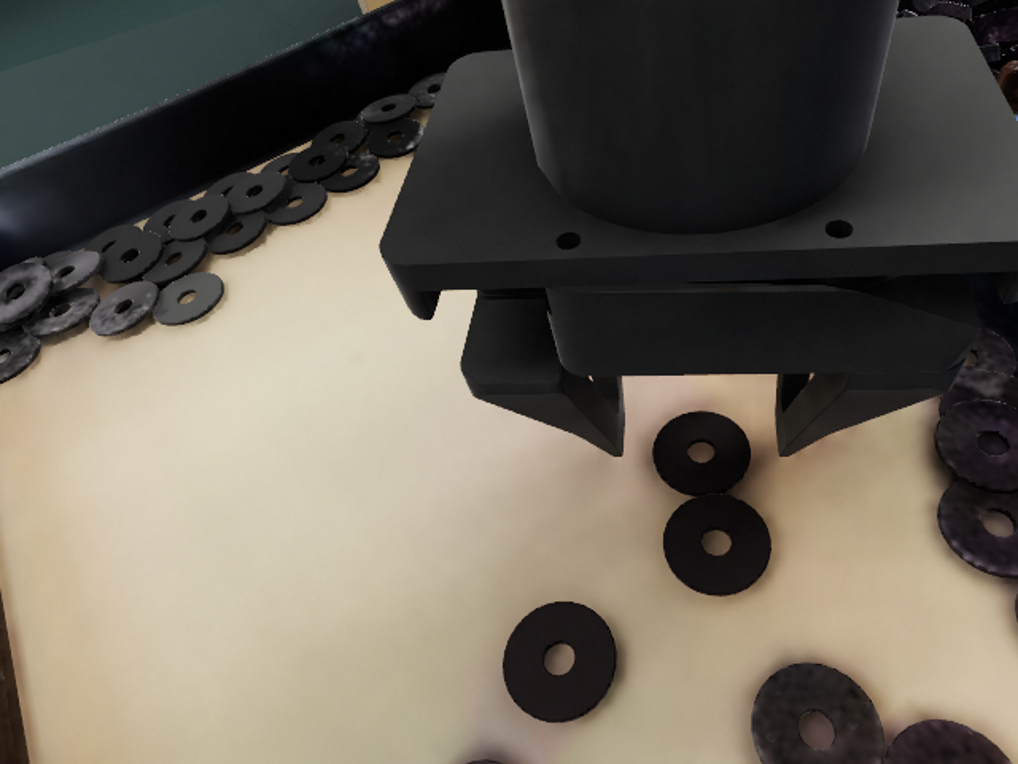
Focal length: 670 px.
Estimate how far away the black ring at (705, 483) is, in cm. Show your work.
Actual span ≈ 2.9 cm
Edge pixels: (652, 453), (750, 453)
Span in the image = 750 - 652 = 98 px
Depth = focal length * actual span / span in the image = 670 * 2.9 / 98 = 19.8 cm
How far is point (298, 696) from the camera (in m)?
0.18
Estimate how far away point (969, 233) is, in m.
0.09
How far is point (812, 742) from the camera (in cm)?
15.5
